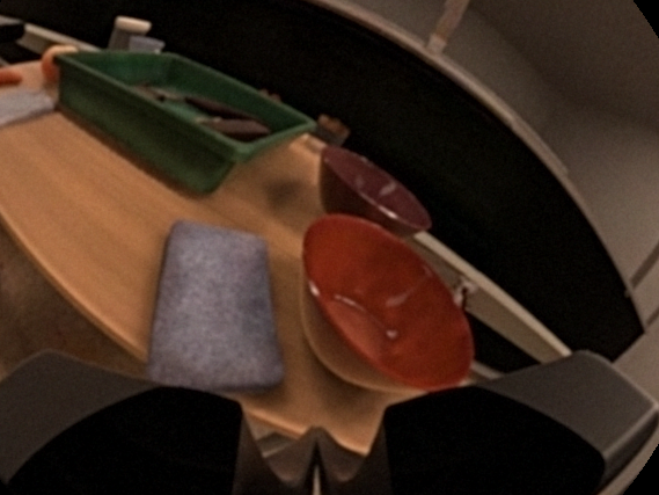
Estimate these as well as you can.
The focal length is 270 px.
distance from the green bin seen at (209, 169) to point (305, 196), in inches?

Just about 5.9 inches.

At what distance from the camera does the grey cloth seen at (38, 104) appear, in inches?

That's 6.2 inches.

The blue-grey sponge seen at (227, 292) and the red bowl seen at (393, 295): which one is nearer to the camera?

The closer one is the blue-grey sponge.

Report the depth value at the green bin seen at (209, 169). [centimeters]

About 21.4 centimeters from the camera.

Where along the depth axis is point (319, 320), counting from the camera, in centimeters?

Around 13.0 centimeters.

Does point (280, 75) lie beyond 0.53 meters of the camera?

Yes

